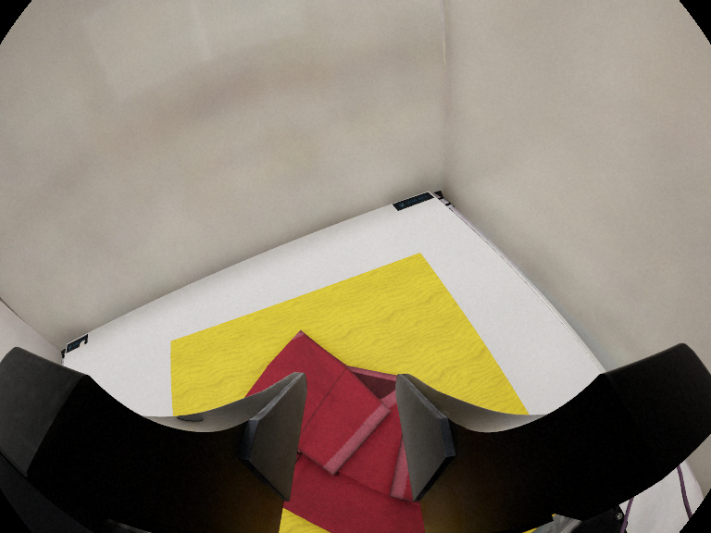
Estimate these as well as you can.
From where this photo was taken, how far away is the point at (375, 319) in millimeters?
391
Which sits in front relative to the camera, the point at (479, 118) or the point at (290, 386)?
point at (290, 386)
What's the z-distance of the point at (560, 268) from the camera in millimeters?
456
